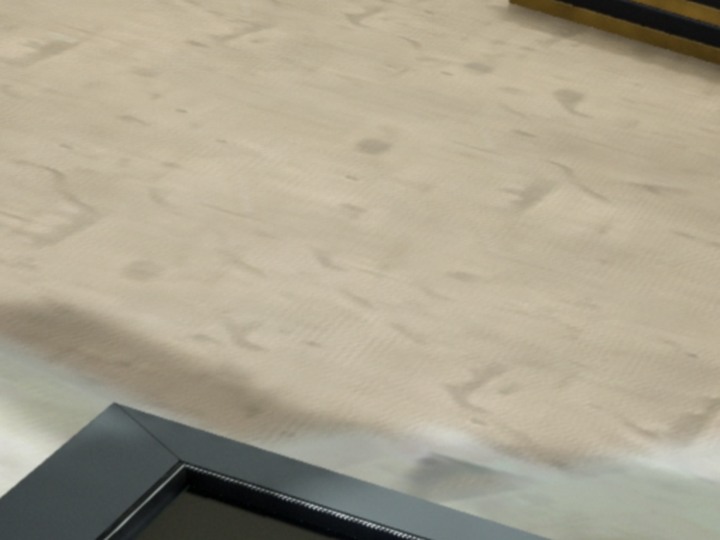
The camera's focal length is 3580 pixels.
1. How far is the spot at 124,465 to the spot at 393,126? [cm]
36.6
2. How far is the spot at 650,391 to the spot at 181,420? [cm]
14.3
3. How far is the spot at 422,413 to the spot at 621,102? [cm]
35.5
4. How far away does the spot at 621,102 sit from the point where this was shot? [cm]
112.5
5. Checking: how far is the spot at 650,391 from my camera right now? [cm]
84.2
6. What is the distance between the camera and the spot at 54,346? [cm]
77.2
7. please estimate depth for the spot at 124,465
[cm]
67.4
